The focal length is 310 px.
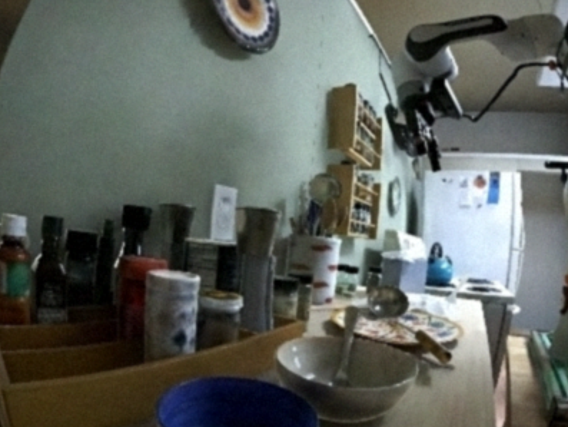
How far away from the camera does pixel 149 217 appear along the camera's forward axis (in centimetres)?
43.1

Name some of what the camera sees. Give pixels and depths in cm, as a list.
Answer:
- white spice can (172,297): 25.6 cm
- blue bowl (202,417): 21.0 cm
- dark sauce bottle (56,293): 26.8 cm

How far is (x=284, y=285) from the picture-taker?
17.70 inches

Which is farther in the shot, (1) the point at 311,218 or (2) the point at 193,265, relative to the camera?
(1) the point at 311,218

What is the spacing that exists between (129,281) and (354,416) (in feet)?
0.819

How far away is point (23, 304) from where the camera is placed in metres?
0.235

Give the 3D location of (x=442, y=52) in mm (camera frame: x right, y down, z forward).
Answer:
(368, -374, 600)

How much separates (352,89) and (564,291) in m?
0.881

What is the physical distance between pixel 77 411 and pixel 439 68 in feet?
2.825

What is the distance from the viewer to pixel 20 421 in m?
0.118

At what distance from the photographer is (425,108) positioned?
65.5cm

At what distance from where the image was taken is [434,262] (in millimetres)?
1331

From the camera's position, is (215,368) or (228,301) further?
(228,301)

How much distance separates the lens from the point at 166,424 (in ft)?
0.564

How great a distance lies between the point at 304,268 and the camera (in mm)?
777

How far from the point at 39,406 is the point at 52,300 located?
6.33 inches

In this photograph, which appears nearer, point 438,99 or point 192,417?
point 192,417

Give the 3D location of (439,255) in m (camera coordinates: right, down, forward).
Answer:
(0.782, 0.211, 1.437)
